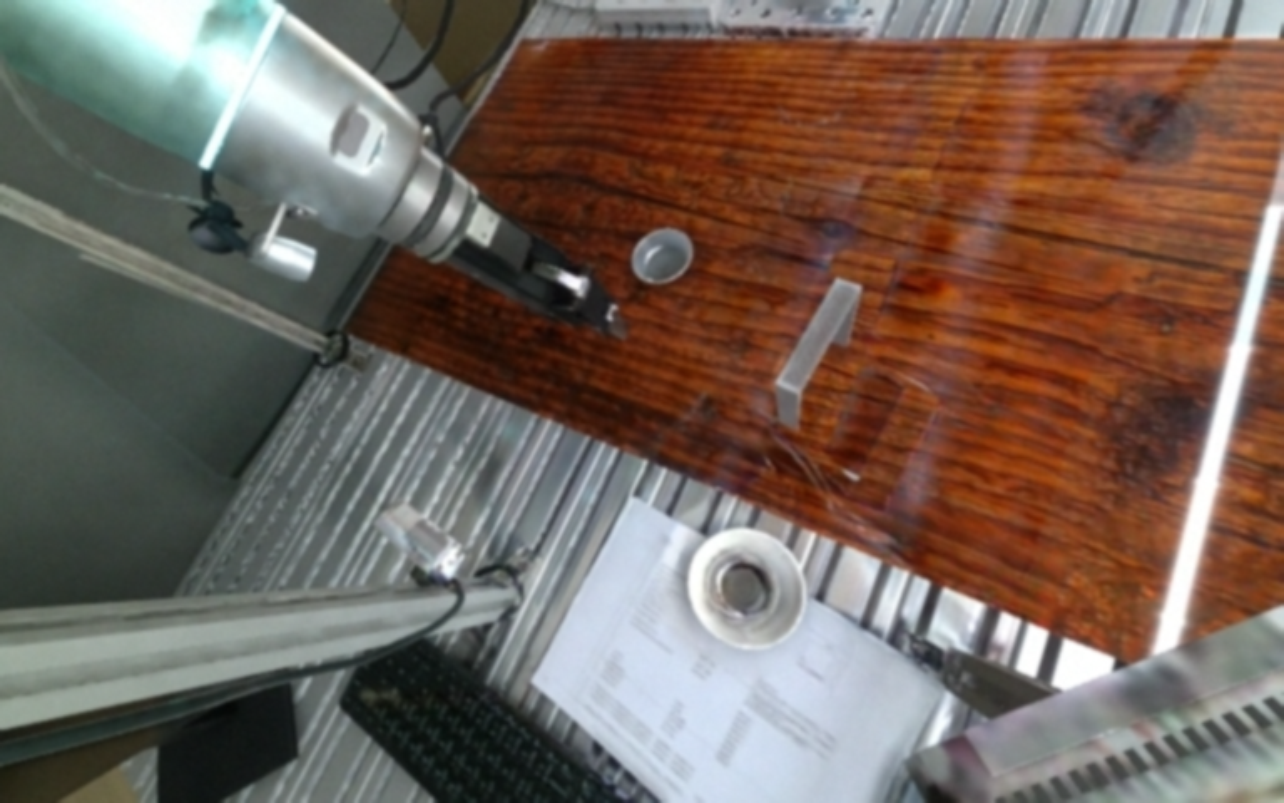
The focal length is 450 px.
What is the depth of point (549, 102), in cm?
73.6
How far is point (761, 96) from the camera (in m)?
0.61
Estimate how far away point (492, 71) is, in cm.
88.1
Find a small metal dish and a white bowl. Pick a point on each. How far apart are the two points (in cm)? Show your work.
Small metal dish: at (672, 250), depth ≈ 57.2 cm
White bowl: at (788, 604), depth ≈ 39.9 cm
Gap in the image plane ≈ 38.0 cm
Depth gap = 57.2 − 39.9 = 17.3 cm
Straight-line distance = √(gap in the image plane² + depth gap²) = √(38.0² + 17.3²) = 41.8 cm
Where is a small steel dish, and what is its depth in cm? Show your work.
Location: (733, 589)
Edges: (716, 613), (767, 562)
Span in pixels = √((767 − 716)² + (613 − 562)²) = 72 px
Real span ≈ 6.5 cm
Distance from the camera = focal length × real span / span in pixels = 450 × 6.5 / 72 = 40.6 cm
